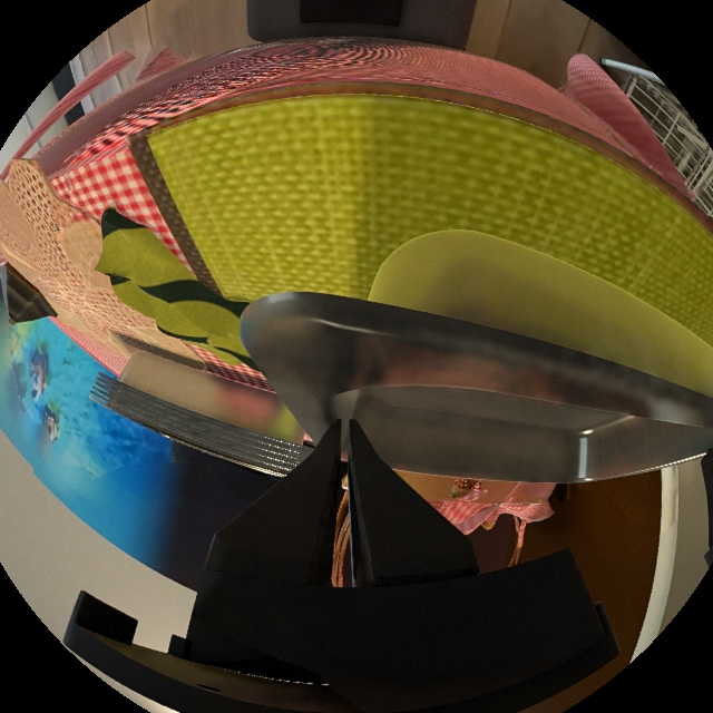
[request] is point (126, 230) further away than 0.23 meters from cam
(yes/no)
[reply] No.
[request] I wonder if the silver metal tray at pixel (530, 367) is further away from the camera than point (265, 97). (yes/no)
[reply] No.
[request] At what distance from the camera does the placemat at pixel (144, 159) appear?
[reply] 0.081 meters.
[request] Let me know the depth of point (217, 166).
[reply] 0.087 meters.
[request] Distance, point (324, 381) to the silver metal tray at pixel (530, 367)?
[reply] 0.038 meters.
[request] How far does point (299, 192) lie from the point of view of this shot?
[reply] 0.096 meters.
